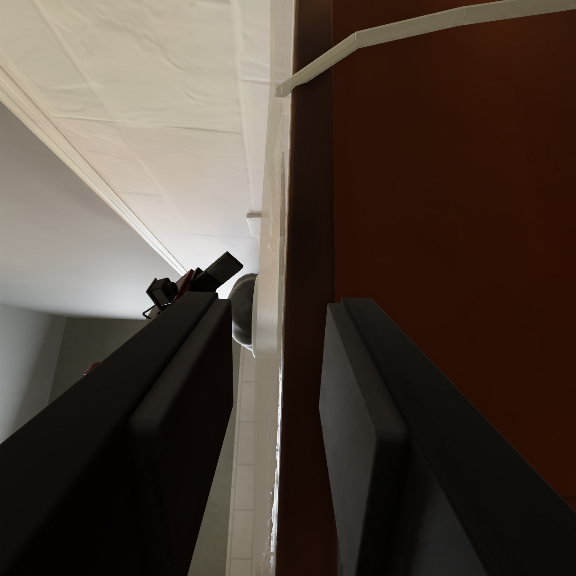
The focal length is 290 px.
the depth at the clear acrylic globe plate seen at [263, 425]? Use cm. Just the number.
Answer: 3.6
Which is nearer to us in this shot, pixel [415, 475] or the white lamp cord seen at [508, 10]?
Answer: pixel [415, 475]
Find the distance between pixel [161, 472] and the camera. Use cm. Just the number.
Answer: 2.8
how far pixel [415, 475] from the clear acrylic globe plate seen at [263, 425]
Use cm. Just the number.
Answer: 1.8
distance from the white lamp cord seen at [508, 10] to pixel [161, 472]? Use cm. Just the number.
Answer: 15.0
